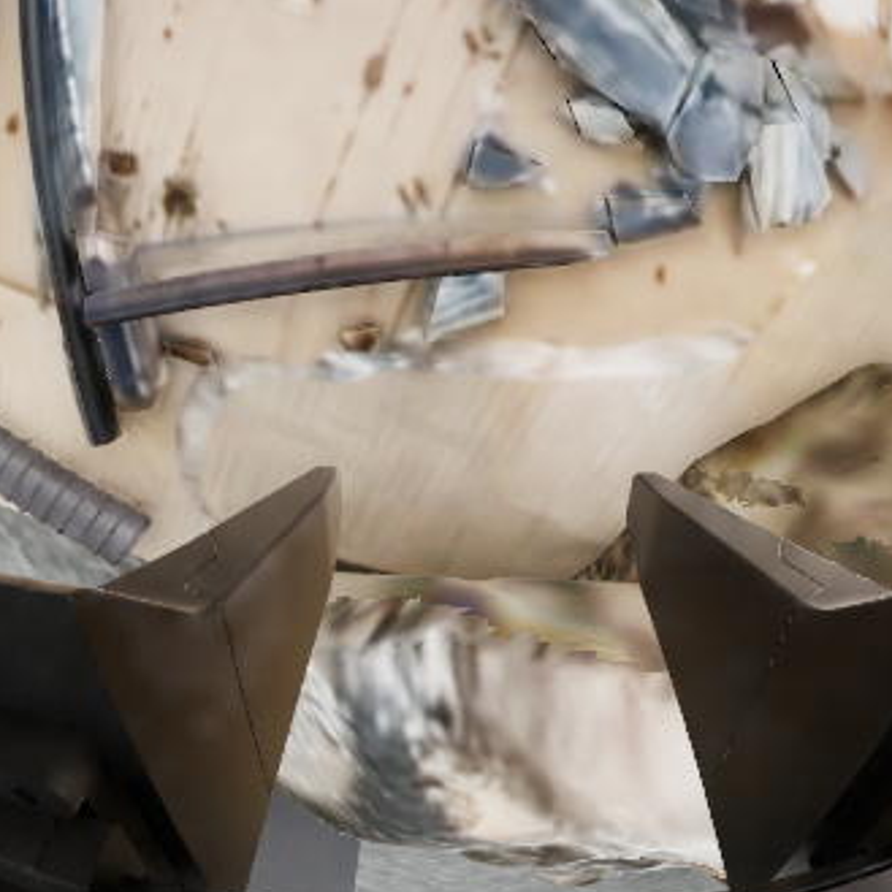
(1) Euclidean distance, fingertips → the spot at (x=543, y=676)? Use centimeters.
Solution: Around 9.1 centimeters
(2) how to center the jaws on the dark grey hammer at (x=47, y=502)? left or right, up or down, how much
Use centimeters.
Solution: 21.7 centimeters left; 9.6 centimeters down
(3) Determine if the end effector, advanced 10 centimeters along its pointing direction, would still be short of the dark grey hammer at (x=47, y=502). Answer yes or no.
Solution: Yes
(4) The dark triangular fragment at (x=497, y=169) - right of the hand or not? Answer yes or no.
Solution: Yes
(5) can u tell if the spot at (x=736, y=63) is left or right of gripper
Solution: Right
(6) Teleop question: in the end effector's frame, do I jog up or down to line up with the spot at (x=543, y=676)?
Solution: Down
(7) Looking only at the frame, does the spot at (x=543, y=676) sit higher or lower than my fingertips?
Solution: Lower
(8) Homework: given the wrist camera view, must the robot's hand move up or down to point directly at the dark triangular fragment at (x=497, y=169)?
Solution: Up
